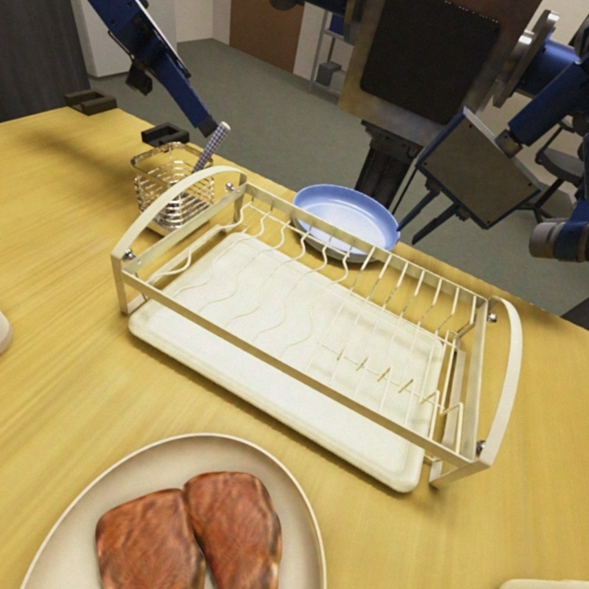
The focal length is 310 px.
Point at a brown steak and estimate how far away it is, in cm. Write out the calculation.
Location: (223, 506)
Edges: (212, 573), (281, 555)
Span in the image = sqrt((281 - 212)^2 + (573 - 555)^2) = 71 px
True span ≈ 5.6 cm
Distance from the camera = focal length * true span / span in the image = 310 * 5.6 / 71 = 24.5 cm
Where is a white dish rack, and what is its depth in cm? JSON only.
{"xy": [443, 449], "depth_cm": 29.0}
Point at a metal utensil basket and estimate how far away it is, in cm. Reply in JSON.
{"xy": [148, 176], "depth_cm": 41.0}
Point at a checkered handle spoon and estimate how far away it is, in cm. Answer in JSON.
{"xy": [219, 131], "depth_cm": 44.3}
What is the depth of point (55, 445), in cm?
29.0
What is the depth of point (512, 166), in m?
0.425
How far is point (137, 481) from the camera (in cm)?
27.8
